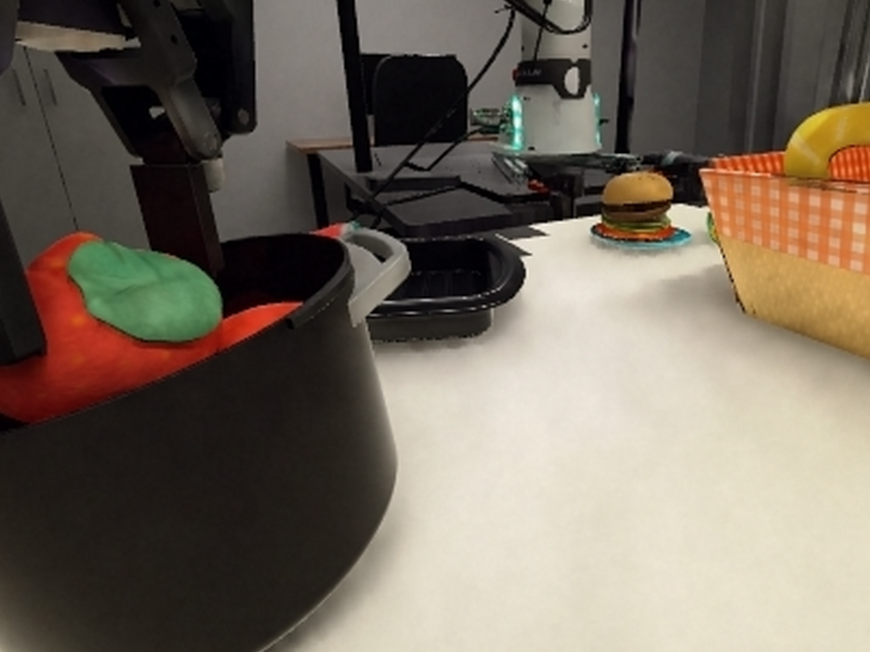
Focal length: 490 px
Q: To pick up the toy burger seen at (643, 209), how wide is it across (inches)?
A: 2.5
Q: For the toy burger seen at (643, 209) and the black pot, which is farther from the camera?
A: toy burger
